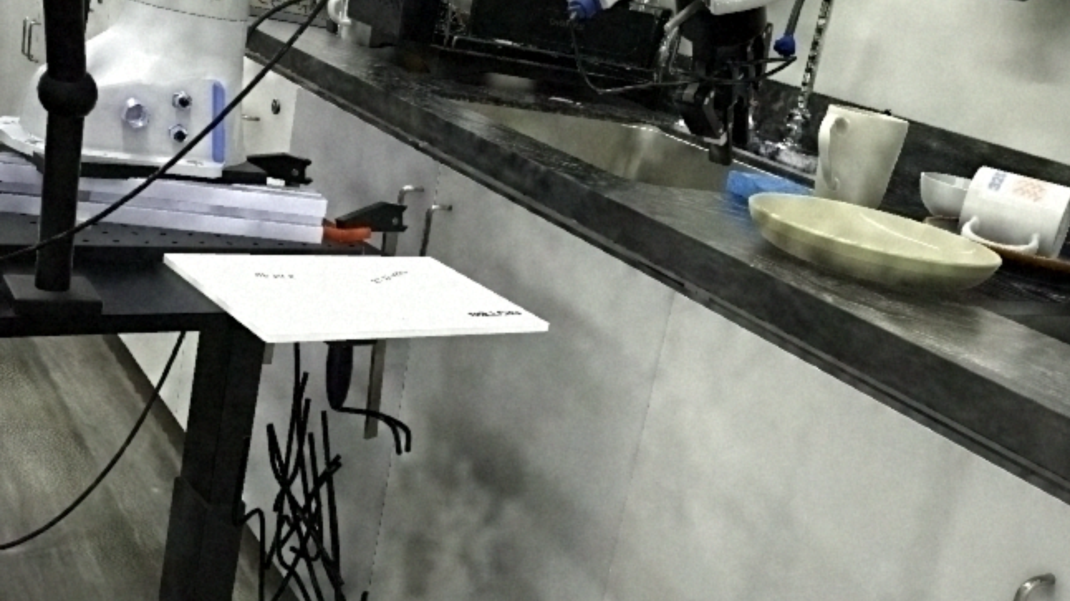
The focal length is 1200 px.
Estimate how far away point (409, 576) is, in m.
1.467
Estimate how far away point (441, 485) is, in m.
1.402
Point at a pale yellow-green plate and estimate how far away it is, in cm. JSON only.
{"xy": [872, 237], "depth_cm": 115.7}
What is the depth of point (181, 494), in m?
1.334
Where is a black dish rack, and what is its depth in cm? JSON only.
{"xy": [453, 58], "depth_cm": 177.1}
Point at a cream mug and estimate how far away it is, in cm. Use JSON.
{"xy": [850, 149], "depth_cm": 134.8}
